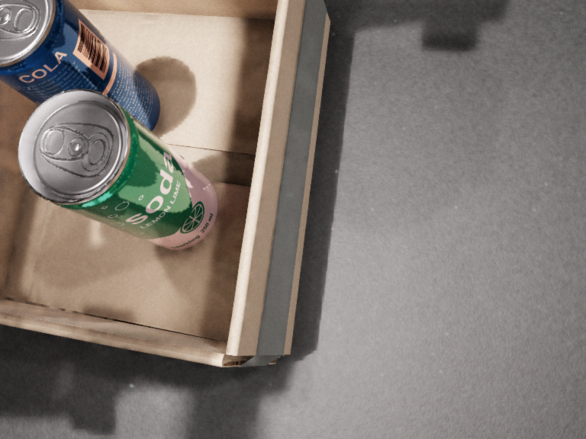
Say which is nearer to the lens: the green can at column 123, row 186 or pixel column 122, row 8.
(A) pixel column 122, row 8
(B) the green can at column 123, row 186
(B) the green can at column 123, row 186
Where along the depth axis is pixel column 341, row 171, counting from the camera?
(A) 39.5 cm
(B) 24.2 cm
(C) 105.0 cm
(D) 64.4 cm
(A) 39.5 cm
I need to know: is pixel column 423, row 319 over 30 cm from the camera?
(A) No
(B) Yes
(B) Yes
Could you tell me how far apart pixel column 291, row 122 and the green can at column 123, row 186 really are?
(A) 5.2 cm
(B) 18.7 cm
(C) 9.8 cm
(C) 9.8 cm
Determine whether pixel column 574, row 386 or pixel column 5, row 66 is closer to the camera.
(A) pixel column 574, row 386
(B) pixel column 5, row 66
(B) pixel column 5, row 66
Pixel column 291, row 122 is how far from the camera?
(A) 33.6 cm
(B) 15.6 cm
(A) 33.6 cm
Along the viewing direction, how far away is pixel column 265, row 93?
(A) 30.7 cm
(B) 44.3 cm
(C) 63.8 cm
(A) 30.7 cm
